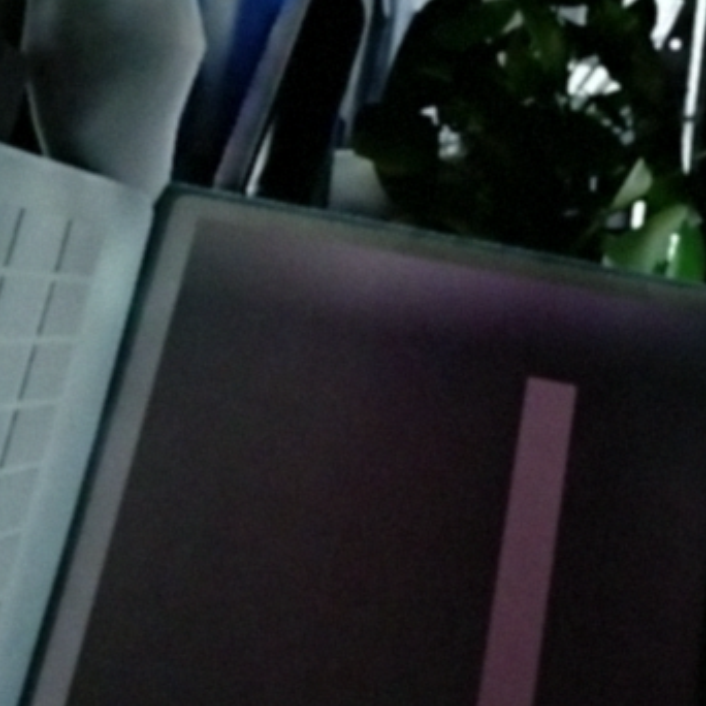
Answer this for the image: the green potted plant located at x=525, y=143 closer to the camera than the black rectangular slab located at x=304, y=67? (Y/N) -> N
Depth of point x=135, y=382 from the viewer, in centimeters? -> The estimated depth of point x=135, y=382 from the camera is 26.2cm.
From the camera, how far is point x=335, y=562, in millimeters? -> Looking through the camera, point x=335, y=562 is about 257mm away.
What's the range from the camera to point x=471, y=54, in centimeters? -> The camera is separated from point x=471, y=54 by 37.3cm.
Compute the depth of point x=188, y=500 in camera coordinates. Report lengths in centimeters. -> Measured from the camera, point x=188, y=500 is 26.1cm away.
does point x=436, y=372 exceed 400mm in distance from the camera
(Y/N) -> N
